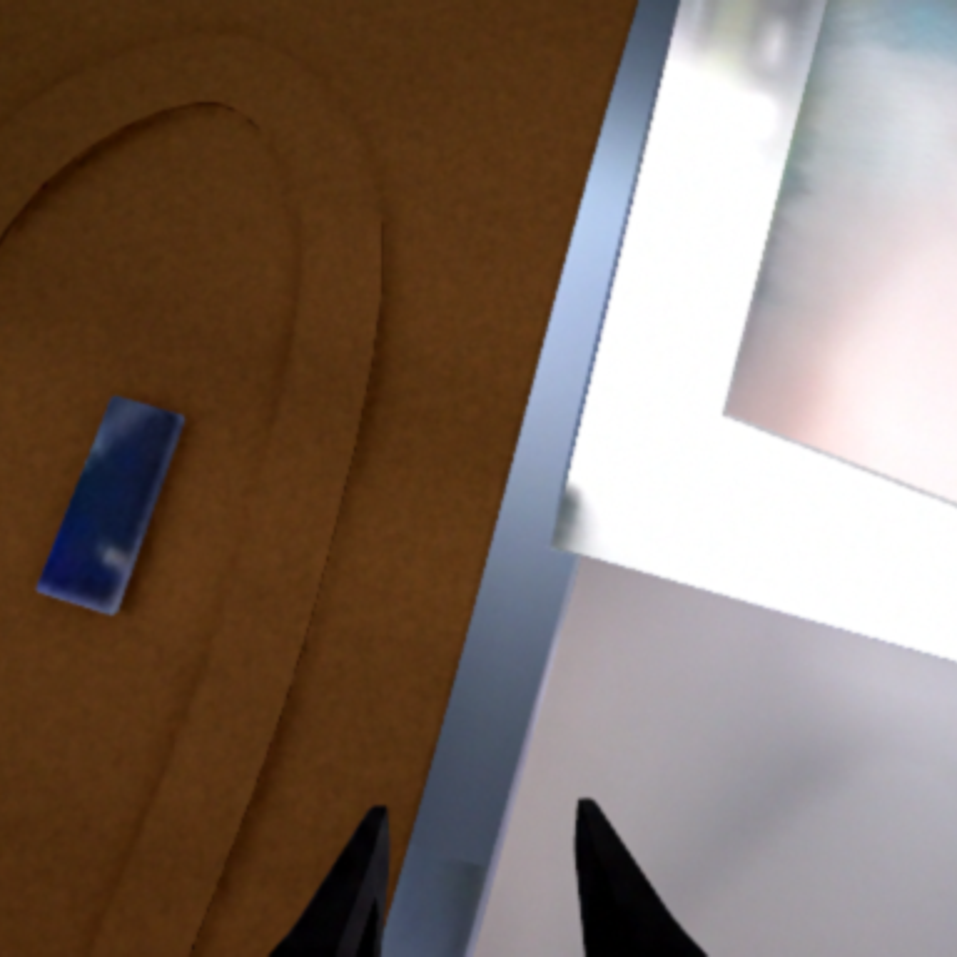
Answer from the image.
Relative to the gripper, pixel [170, 890] is on the left.
Relative to the gripper, the dark blue rectangular slab is on the left.
Relative to the gripper, pixel [225, 499] is on the left.
